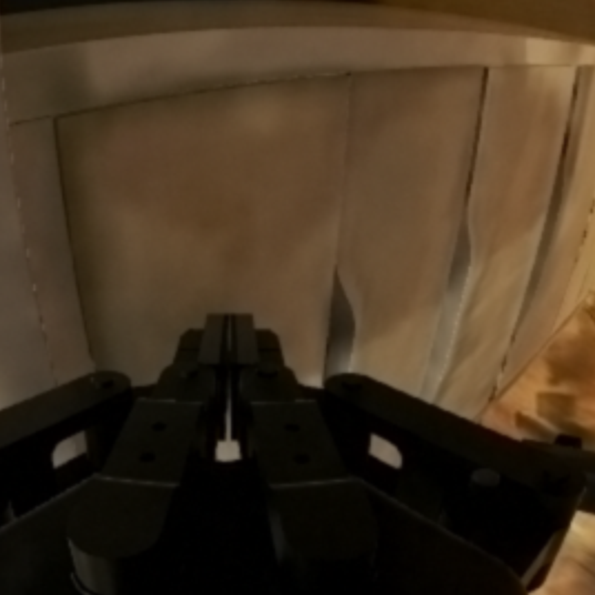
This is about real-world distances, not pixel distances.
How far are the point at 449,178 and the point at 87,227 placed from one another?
184 mm

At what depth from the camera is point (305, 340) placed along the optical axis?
219 mm

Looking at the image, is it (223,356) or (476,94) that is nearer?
(223,356)

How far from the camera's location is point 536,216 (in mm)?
374

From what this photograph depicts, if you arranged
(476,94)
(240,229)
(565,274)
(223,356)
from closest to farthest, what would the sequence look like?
(223,356), (240,229), (476,94), (565,274)

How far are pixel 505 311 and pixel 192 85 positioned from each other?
1.138 ft

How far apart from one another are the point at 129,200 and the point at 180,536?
9.3 centimetres

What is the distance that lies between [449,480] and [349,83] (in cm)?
13.8

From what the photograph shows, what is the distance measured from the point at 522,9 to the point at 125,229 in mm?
720

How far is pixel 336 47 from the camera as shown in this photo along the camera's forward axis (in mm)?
163

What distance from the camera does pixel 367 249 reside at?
0.23 metres

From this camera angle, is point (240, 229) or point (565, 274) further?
point (565, 274)

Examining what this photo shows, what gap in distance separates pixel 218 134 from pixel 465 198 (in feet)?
0.57

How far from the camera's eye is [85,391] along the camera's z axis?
102 mm

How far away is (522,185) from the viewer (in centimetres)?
32.8

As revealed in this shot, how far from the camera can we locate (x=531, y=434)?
2.828 ft

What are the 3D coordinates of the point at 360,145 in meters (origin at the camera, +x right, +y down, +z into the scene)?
(0.024, -0.057, 0.193)

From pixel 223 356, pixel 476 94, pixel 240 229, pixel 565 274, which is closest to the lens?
pixel 223 356

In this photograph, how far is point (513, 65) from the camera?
0.855 ft

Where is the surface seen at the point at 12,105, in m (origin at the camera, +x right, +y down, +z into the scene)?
(-0.064, -0.043, 0.102)

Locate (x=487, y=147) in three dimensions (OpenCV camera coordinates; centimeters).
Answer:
(10.4, -7.9, 26.7)

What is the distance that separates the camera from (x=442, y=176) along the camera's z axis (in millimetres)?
246
